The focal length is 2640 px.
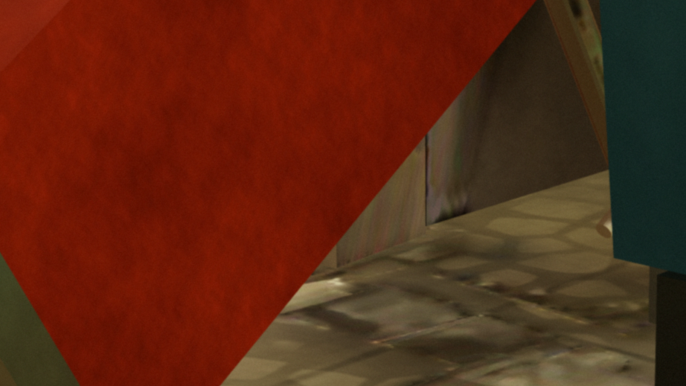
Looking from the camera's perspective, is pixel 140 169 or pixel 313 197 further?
pixel 313 197

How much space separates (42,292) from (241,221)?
0.252 metres

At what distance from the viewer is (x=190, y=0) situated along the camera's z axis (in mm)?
2367

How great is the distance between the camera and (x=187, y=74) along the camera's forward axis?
93.62 inches

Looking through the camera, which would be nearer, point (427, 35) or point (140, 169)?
point (140, 169)

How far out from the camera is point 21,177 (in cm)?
224.3

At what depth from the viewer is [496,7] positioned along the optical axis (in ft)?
8.888

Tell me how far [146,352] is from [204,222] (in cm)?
13.1

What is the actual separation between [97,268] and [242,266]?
18.8 centimetres

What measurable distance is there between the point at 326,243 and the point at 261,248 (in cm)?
9.3

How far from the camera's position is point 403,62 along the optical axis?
102.67 inches

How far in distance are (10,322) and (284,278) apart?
348mm

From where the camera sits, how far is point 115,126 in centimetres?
231.8

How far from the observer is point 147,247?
2.371 metres

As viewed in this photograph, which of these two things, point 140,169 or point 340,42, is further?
point 340,42

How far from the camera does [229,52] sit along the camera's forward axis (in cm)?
241.5

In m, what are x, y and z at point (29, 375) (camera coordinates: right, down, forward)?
(-0.271, 0.158, 2.284)

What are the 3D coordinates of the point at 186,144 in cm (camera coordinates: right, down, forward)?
(-14.2, -4.4, 239.0)

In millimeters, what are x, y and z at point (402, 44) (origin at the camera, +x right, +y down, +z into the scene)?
(58, -146, 2602)

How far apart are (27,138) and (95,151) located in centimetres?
8.3

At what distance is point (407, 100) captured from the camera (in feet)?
8.597
